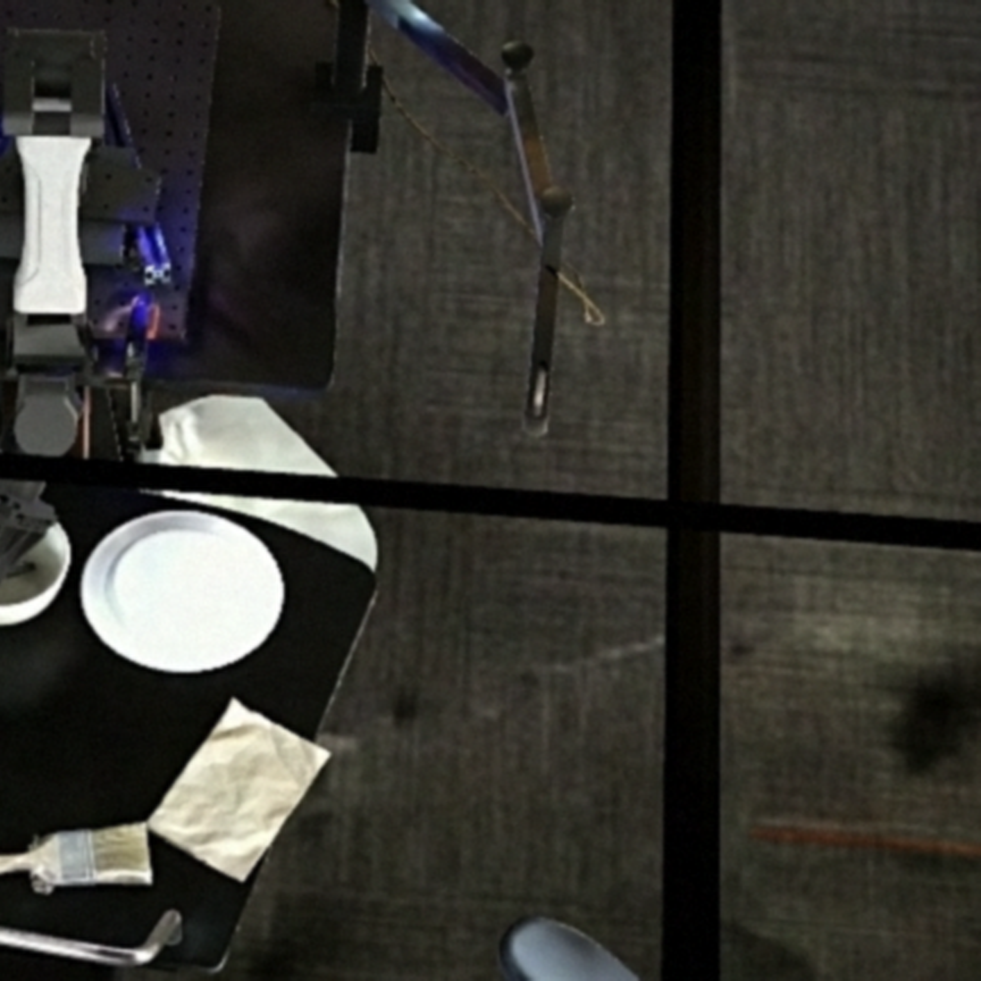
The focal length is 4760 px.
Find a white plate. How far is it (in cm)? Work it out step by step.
Location: (232, 587)
Endpoints: (81, 591), (283, 591)
Size in the image = 283 − 81 = 202 px
Real size ≈ 19.3 cm
Distance = focal length × real size ÷ size in the image = 4760 × 19.3 ÷ 202 = 454.8 cm
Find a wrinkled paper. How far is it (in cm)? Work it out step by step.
Location: (223, 827)
Endpoints: (191, 759), (283, 821)
Size in the image = √((283 − 191)² + (821 − 759)²) = 111 px
Real size ≈ 10.7 cm
Distance = focal length × real size ÷ size in the image = 4760 × 10.7 ÷ 111 = 458.8 cm
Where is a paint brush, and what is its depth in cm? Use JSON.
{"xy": [112, 864], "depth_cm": 433.5}
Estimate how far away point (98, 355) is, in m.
4.63
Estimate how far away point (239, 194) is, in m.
4.76
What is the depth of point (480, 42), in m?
5.98
